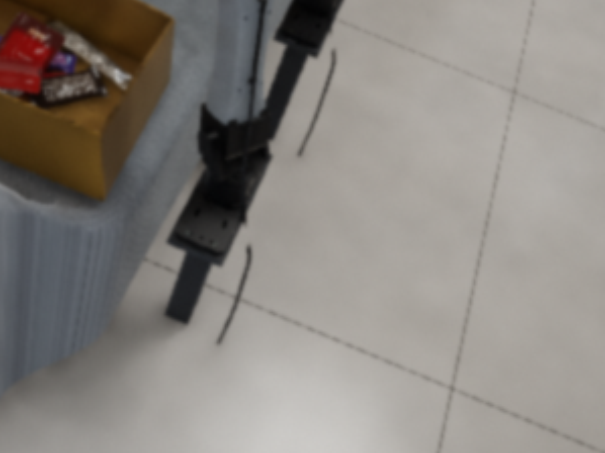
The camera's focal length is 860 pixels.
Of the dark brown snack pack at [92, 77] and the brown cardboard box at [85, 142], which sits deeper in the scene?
the dark brown snack pack
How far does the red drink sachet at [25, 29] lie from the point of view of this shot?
~115.2 cm
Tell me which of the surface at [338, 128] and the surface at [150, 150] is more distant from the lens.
the surface at [338, 128]
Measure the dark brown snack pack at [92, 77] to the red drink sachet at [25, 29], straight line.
~11.0 cm
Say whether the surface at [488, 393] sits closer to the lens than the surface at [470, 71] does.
yes
